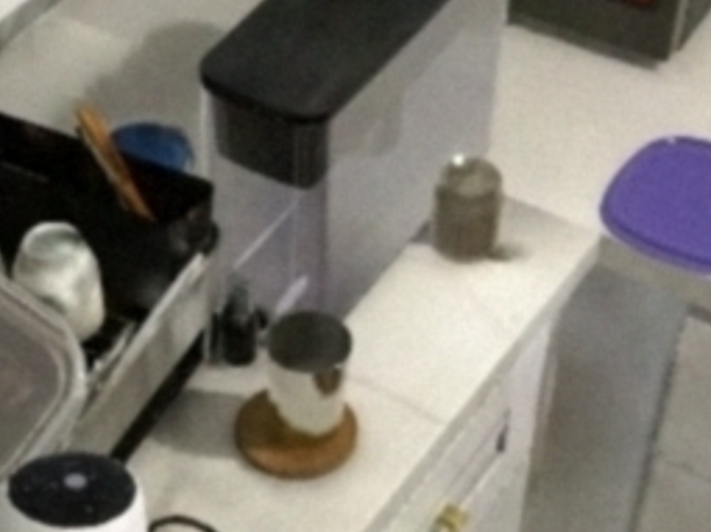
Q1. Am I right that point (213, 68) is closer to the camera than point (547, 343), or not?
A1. yes

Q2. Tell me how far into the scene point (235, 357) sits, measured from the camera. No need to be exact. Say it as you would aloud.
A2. one hundred forty-seven centimetres

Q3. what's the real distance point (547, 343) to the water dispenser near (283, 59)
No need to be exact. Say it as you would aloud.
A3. forty-eight centimetres

